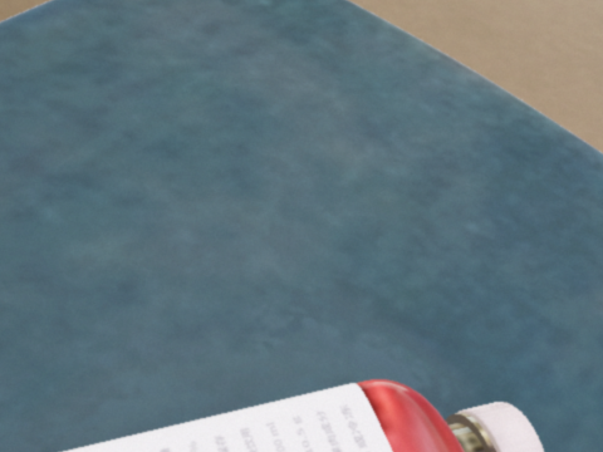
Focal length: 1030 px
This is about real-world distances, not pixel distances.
Straight-line distance, pixel (54, 8) to pixel (283, 55): 0.10 m.
The vector from pixel (77, 294) to pixel (163, 309) has a length of 0.03 m.
A straight line from pixel (312, 109) to pixel (560, 417) would be 0.18 m long.
